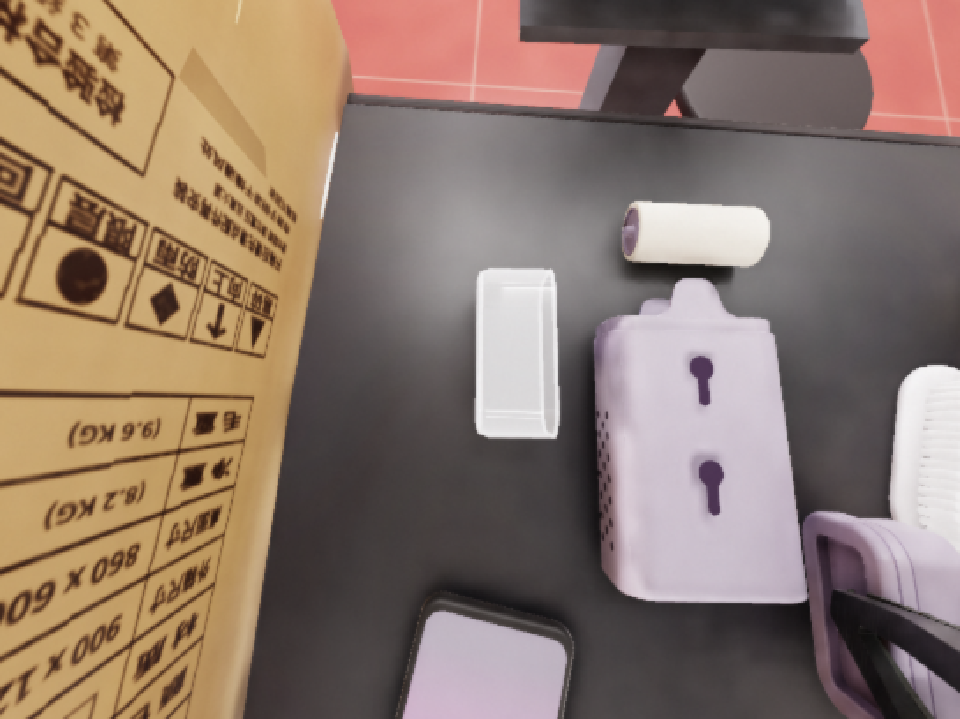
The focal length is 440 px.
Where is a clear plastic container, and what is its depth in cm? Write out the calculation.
Pixel: (506, 305)
Endpoints: (517, 270), (517, 436)
Size in the image = 436 - 270 = 166 px
Real size ≈ 7.0 cm
Depth = focal length · real size / size in the image = 440 · 7.0 / 166 = 18.6 cm
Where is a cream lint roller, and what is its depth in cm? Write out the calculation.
Pixel: (647, 224)
Endpoints: (694, 264), (697, 204)
Size in the image = √((697 - 694)² + (264 - 204)²) = 60 px
Real size ≈ 2.9 cm
Depth = focal length · real size / size in the image = 440 · 2.9 / 60 = 21.3 cm
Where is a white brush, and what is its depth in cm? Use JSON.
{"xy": [948, 481], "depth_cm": 19.5}
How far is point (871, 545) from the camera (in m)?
0.16
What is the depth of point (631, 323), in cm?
18.7
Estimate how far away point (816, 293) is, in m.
0.23
